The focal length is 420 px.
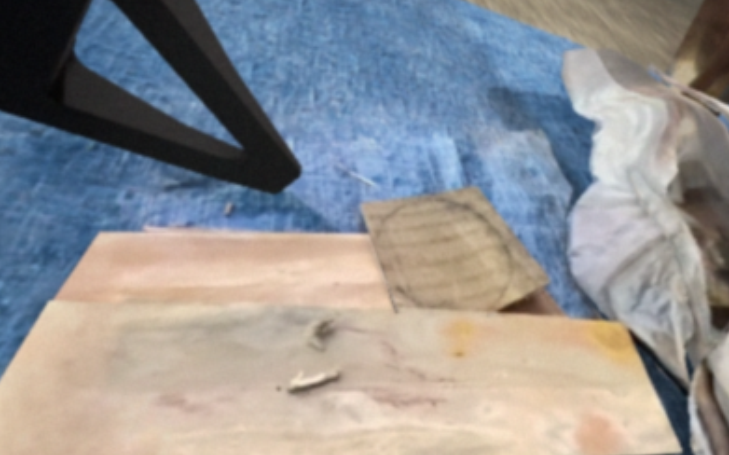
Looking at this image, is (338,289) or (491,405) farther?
(338,289)

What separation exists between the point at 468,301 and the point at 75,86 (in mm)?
409

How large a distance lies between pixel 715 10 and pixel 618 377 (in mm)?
583

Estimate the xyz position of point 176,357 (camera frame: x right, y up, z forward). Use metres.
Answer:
(-0.145, -0.107, 0.342)

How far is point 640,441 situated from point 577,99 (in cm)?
50.2

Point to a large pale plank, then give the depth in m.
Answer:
(71, 431), 0.297 m

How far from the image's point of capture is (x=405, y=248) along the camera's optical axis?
1.602 ft

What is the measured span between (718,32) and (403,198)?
0.55 meters

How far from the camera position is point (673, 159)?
19.22 inches

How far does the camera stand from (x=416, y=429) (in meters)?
0.34

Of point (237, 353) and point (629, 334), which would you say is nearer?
point (237, 353)

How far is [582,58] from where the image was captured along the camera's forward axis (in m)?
0.68

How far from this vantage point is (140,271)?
406 millimetres

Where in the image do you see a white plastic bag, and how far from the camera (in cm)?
(694, 215), 45.6 cm

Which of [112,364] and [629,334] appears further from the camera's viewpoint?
[629,334]

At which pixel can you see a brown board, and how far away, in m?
(446, 237), 0.514 m

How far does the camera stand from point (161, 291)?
395mm

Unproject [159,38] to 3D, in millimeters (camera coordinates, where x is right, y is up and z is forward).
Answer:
(-43, 40, 100)

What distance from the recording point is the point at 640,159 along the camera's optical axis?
0.52 m

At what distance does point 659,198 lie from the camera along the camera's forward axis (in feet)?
1.63
